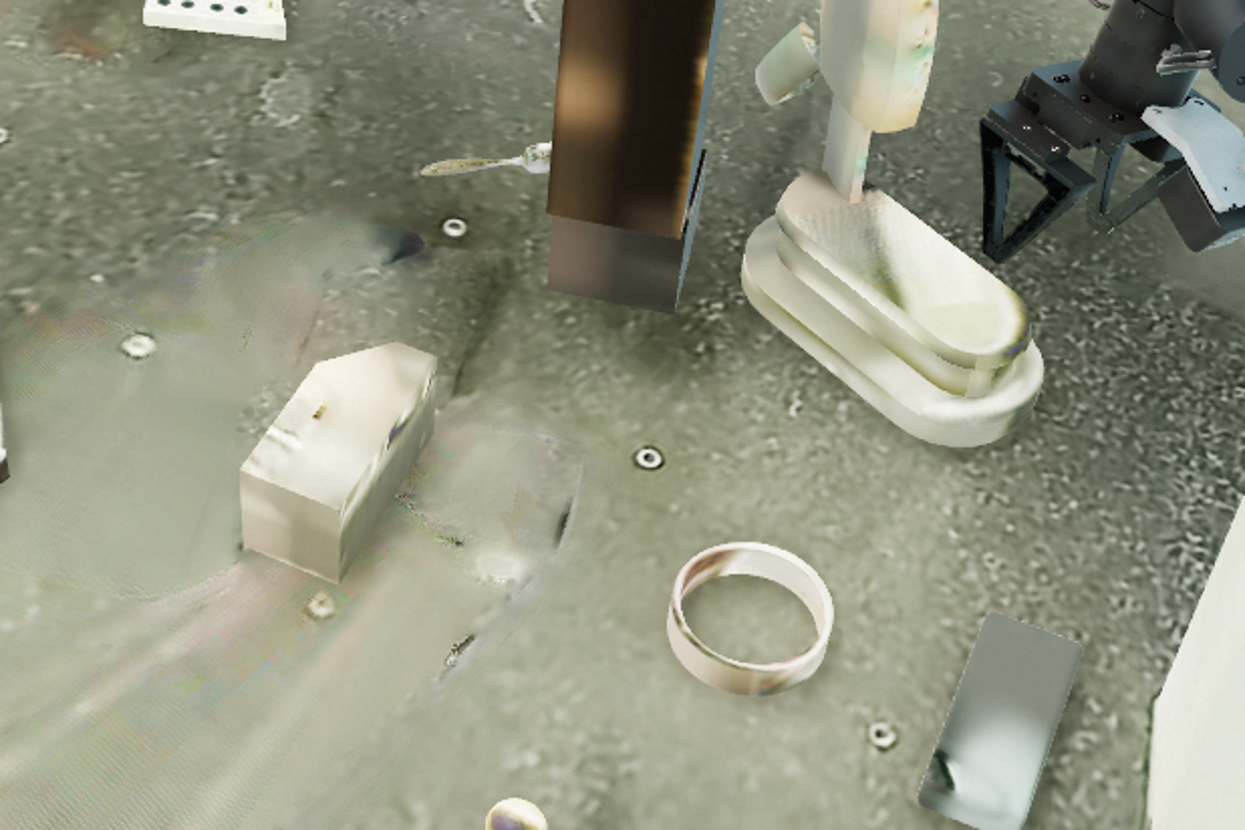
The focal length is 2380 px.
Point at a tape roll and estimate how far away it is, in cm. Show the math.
Location: (800, 665)
Opposite edges: (671, 606), (829, 632)
Apparent size = sqrt((829 - 671)^2 + (632 - 606)^2) = 160 px
Actual size ≈ 8.3 cm
Depth = focal length * actual size / apparent size = 2380 * 8.3 / 160 = 123.5 cm
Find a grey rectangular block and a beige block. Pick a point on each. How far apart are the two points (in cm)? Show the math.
Grey rectangular block: pixel (1024, 716), depth ≈ 120.4 cm
Beige block: pixel (371, 409), depth ≈ 127.3 cm
Difference across the image ≈ 36.7 cm
Depth difference = 127.3 - 120.4 = 6.9 cm
Distance = sqrt(difference across the image^2 + depth difference^2) = sqrt(36.7^2 + 6.9^2) = 37.3 cm
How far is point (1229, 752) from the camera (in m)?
1.10
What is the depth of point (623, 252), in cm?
122.7
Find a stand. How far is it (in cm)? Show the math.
Location: (929, 371)
Opposite edges: (804, 22), (927, 441)
Apparent size = sqrt((927 - 804)^2 + (441 - 22)^2) = 437 px
Actual size ≈ 25.3 cm
Depth = focal length * actual size / apparent size = 2380 * 25.3 / 437 = 137.8 cm
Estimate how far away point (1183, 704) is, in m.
1.17
